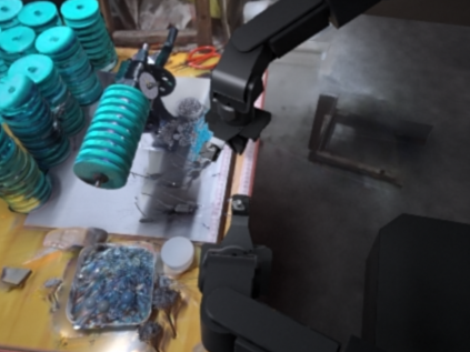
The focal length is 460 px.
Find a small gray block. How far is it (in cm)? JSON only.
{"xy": [18, 279], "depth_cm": 73.8}
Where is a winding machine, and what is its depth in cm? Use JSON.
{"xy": [110, 167], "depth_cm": 64.0}
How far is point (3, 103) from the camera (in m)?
0.747
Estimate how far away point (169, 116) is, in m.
0.917
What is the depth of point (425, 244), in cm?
121.1
